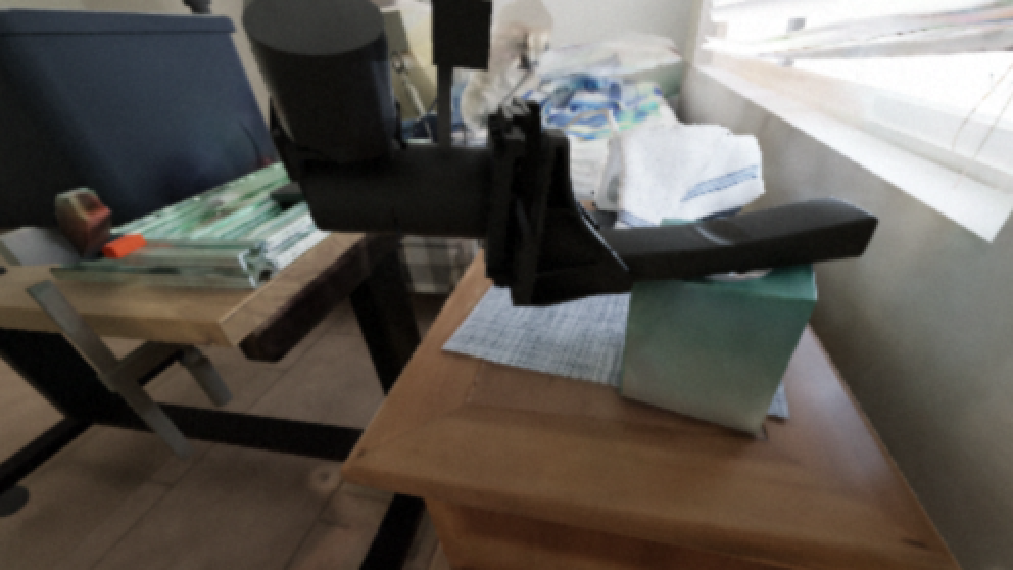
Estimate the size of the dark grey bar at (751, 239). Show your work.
Real size ≈ 17.2 cm
Opposite edges: (619, 258), (878, 222)
Apparent size = sqrt((878 - 619)^2 + (258 - 222)^2) = 261 px
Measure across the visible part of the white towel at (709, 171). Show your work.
Real size ≈ 21.0 cm
Opposite edges: (619, 177), (761, 169)
Apparent size = sqrt((761 - 619)^2 + (177 - 169)^2) = 142 px
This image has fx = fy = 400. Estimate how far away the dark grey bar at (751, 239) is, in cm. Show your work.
Depth = focal length * real size / apparent size = 400 * 17.2 / 261 = 26.4 cm
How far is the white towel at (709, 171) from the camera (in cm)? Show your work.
Depth = focal length * real size / apparent size = 400 * 21.0 / 142 = 59.2 cm
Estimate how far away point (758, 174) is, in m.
0.60
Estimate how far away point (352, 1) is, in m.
0.18
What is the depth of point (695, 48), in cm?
170.3
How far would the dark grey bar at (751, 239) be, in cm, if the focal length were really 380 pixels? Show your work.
Depth = focal length * real size / apparent size = 380 * 17.2 / 261 = 25.0 cm
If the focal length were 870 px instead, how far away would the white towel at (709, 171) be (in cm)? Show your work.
Depth = focal length * real size / apparent size = 870 * 21.0 / 142 = 128.7 cm
